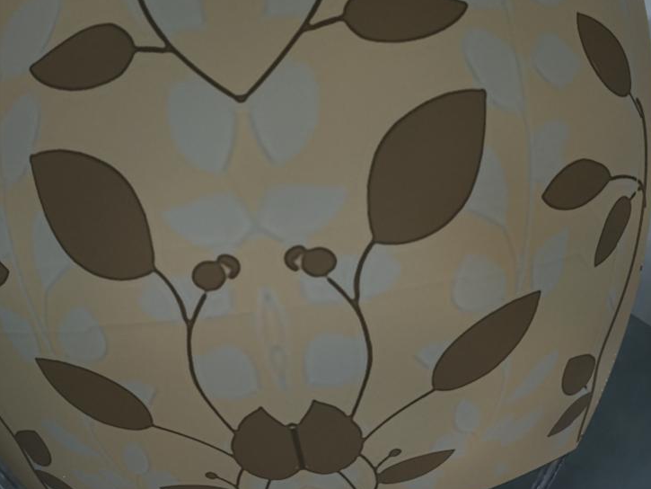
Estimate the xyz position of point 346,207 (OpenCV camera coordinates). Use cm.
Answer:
(1.6, -2.9, 27.2)

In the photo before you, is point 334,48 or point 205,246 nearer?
point 334,48

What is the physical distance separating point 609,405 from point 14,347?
2079mm

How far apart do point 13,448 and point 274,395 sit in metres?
0.464

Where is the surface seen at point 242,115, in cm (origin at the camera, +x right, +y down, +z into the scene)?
(-6.1, -9.5, 24.0)

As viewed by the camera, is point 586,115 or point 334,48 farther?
point 586,115

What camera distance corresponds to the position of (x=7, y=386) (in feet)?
0.935

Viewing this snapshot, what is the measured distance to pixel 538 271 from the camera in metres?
0.317

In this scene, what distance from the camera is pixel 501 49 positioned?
244 millimetres

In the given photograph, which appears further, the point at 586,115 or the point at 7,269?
the point at 586,115

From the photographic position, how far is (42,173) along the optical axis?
228mm

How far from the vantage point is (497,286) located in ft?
1.033

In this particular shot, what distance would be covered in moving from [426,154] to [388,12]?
0.392 ft

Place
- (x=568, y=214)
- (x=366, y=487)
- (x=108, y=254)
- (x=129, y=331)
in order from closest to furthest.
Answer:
1. (x=108, y=254)
2. (x=129, y=331)
3. (x=568, y=214)
4. (x=366, y=487)

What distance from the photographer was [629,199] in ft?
1.018

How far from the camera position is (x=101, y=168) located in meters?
0.236

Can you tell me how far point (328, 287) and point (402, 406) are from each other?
0.568 feet

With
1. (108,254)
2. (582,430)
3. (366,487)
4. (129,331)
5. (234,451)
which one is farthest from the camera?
(582,430)

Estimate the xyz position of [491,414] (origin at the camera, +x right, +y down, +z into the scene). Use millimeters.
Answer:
(214, 220, 378)

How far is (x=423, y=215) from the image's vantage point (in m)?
0.282

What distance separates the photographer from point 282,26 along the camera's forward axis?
0.731 ft

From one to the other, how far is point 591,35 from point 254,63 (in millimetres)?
345

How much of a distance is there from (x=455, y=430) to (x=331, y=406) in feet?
0.577
